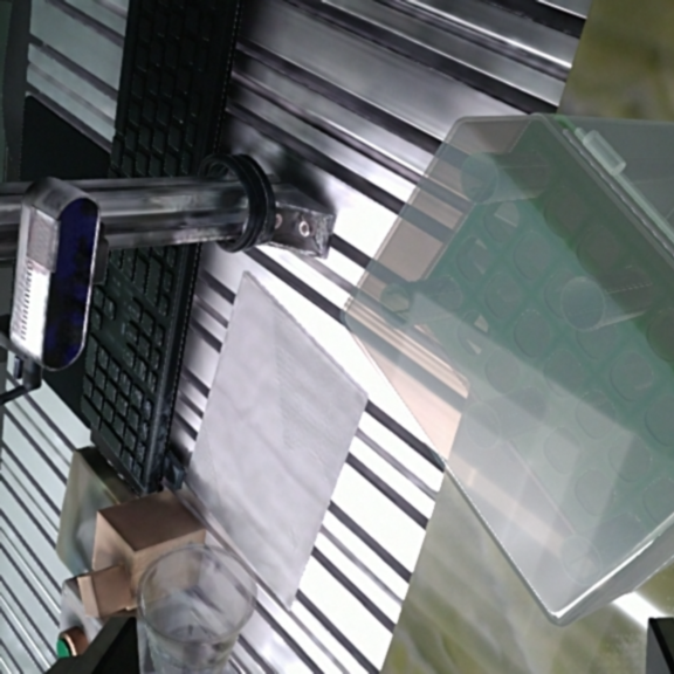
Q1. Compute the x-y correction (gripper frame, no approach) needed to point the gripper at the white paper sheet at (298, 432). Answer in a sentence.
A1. Aligning the claw with the white paper sheet at (298, 432) in the tool frame takes 8.5 cm left and 8.4 cm down.

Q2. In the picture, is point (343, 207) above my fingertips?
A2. Yes.

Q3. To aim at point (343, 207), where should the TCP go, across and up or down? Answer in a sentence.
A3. Getting the TCP in line with point (343, 207) takes 5.0 cm left and 5.9 cm up.

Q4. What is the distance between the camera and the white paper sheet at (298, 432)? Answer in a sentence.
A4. The distance from the camera to the white paper sheet is 62.0 cm.

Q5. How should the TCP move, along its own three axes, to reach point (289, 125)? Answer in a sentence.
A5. Reaching point (289, 125) means the fingers travel 8.5 cm left, 10.6 cm up and 40.8 cm forward.

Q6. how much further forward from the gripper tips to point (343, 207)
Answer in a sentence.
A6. The axial distance from the jaws to point (343, 207) is 37.6 cm.

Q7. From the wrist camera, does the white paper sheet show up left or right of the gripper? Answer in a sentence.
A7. With respect to the fingers, the white paper sheet is located on the left.

